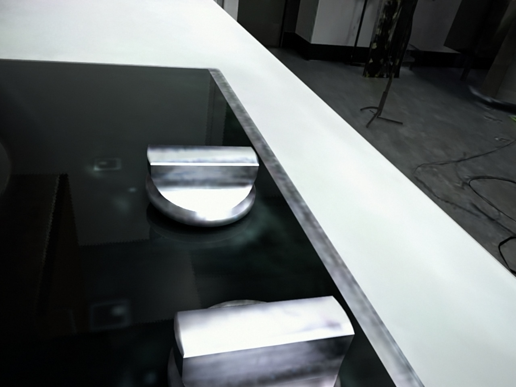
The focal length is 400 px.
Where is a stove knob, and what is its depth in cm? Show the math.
Position in the image: (215, 187)
Edge pixels: (145, 185), (255, 187)
Span in the image = sqrt((255 - 145)^2 + (187 - 185)^2) = 110 px
Real span ≈ 4.0 cm
Depth = focal length * real span / span in the image = 400 * 4.0 / 110 = 14.5 cm
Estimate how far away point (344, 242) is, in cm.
15.8
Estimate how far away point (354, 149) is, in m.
0.229
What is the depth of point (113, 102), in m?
0.222
